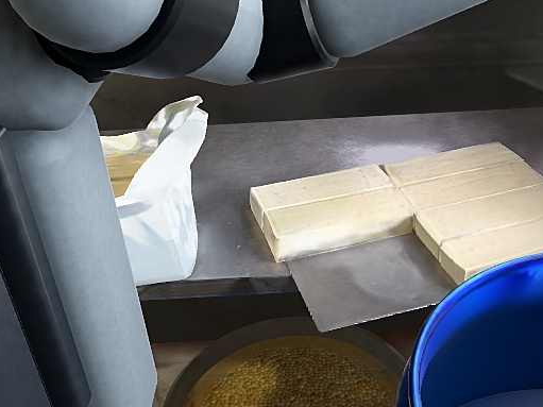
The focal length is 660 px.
With pixel <155, 36> set to zero depth, the grey rectangular sheet at <403, 280> sits at 59.1 centimeters.
The camera's distance to the cream tofu block at <462, 214> comes out to 96.6 centimeters.
The 3D distance between the grey rectangular sheet at <403, 280> and the cream tofu block at <462, 214> comes to 14.6 centimeters.
Pixel <451, 191> sits 102.6 centimeters from the camera.
